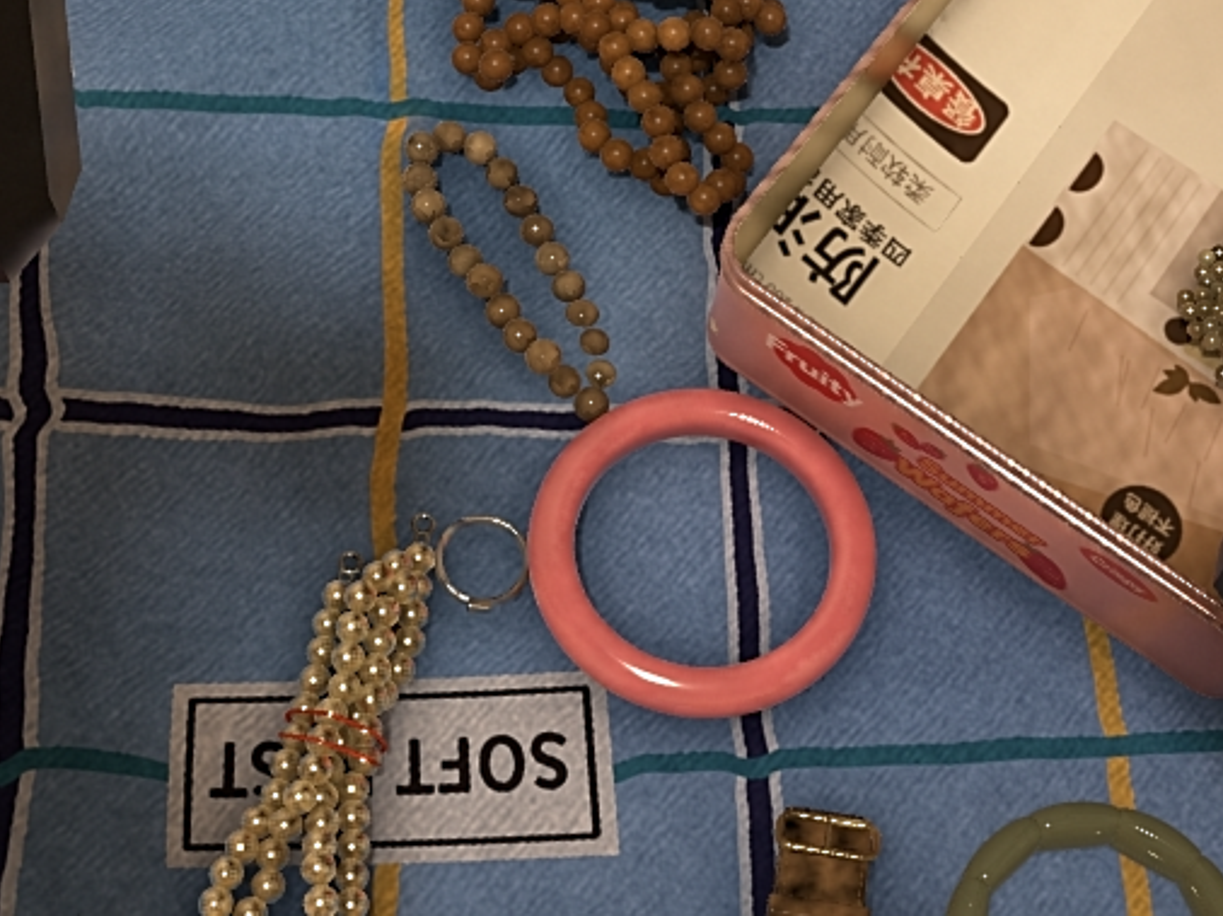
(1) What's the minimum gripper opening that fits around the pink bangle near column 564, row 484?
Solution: Approx. 7.9 centimeters
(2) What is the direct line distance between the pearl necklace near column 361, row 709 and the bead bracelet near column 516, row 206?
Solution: Approx. 12.8 centimeters
